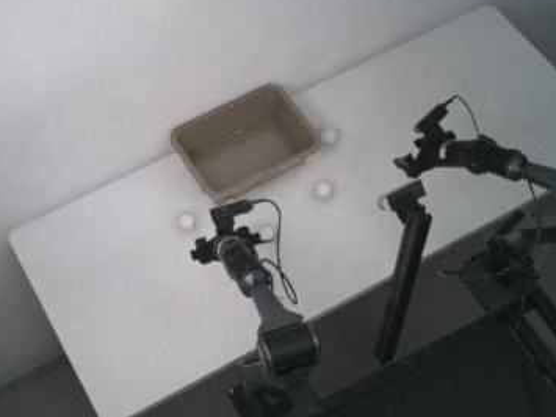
Give an estimate of the overall length of the brown bin at x=213, y=140. Reply in plain English. Measured along its longest side, the brown bin at x=213, y=140 is about 0.30m.
The brown bin at x=213, y=140 — how wide is it in reality? Reply in plain English. Measured across, the brown bin at x=213, y=140 comes to 0.21m.
